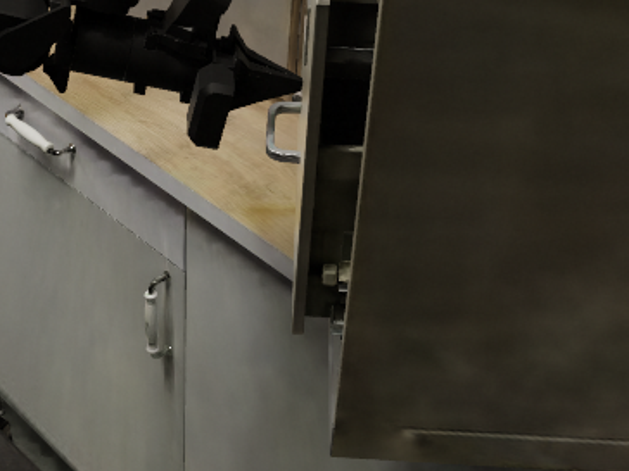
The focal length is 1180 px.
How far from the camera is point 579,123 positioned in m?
0.849

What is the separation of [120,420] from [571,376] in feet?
3.227

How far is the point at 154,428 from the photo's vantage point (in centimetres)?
173.8

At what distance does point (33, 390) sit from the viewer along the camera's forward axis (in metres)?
2.032

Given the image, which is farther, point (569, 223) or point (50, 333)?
point (50, 333)

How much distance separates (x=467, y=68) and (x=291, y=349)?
633 millimetres

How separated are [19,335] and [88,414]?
20.1cm

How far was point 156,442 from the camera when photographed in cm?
175.2

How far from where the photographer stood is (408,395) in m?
1.007

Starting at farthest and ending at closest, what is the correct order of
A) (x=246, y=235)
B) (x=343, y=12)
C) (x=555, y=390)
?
(x=246, y=235) → (x=343, y=12) → (x=555, y=390)

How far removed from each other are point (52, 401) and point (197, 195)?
0.761 metres

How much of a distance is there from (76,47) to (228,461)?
0.784 meters

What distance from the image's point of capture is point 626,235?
35.70 inches

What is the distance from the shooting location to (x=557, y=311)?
0.951 metres

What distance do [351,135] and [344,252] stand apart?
169 mm

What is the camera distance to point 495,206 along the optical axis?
2.925 ft

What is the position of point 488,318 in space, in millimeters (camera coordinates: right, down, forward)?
(139, 66, 956)

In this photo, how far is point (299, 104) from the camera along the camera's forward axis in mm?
1106

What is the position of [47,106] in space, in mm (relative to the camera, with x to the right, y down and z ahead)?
(-354, -172, 1557)

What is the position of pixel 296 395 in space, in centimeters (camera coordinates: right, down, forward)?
(-2.2, 19.2, 141.9)

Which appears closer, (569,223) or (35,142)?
(569,223)

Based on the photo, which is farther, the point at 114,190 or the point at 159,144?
the point at 114,190

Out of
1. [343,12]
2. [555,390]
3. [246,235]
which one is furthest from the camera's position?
[246,235]
